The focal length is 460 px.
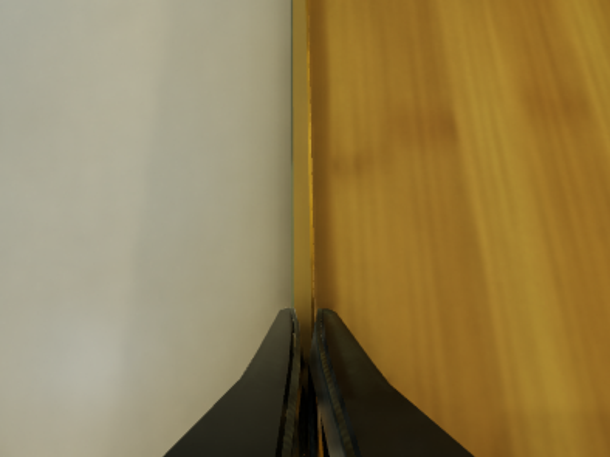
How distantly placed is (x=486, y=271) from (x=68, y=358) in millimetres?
111

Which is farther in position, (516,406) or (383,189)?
(383,189)

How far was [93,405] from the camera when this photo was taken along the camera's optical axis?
10.9 cm

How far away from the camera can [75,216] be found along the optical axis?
0.428 ft

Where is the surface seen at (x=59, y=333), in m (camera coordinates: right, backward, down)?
(-0.064, -0.116, 0.028)

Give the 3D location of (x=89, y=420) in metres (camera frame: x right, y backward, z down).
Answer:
(-0.053, -0.107, 0.047)

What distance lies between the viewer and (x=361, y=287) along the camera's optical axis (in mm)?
119

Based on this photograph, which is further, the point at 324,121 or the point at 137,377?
the point at 324,121

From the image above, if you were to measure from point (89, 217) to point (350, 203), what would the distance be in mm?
76

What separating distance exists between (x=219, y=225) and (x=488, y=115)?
0.292 ft

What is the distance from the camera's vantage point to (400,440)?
0.174ft

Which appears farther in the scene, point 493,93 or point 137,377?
point 493,93

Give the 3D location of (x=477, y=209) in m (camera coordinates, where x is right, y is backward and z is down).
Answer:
(0.048, -0.130, -0.005)

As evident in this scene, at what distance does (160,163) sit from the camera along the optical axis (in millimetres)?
139

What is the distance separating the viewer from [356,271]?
0.395 feet

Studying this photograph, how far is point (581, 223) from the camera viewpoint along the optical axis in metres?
0.129

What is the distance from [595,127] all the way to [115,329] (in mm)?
152

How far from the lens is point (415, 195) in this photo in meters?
0.131

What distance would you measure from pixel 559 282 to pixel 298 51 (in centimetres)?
9.5

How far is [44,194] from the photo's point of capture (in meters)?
0.133
